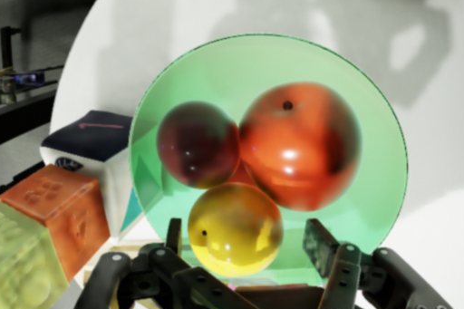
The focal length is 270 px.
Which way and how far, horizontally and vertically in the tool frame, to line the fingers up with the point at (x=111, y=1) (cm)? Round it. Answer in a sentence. To line the gripper up with the point at (x=111, y=1) in its own frame, it should move 10 cm left and 17 cm up.
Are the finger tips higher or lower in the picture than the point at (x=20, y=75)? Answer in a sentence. The finger tips are lower in the picture.
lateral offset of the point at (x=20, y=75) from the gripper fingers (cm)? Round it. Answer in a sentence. The lateral shift required before the jaws line up with the point at (x=20, y=75) is 28 cm left.
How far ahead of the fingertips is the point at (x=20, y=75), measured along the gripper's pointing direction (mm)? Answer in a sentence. In the gripper's forward direction, the gap from the tips to the point at (x=20, y=75) measures 186 mm.
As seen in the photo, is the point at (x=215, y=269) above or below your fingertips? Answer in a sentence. In the photo, the point at (x=215, y=269) is below the fingertips.
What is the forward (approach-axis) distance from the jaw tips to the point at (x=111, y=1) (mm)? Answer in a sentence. In the gripper's forward direction, the gap from the tips to the point at (x=111, y=1) measures 72 mm.
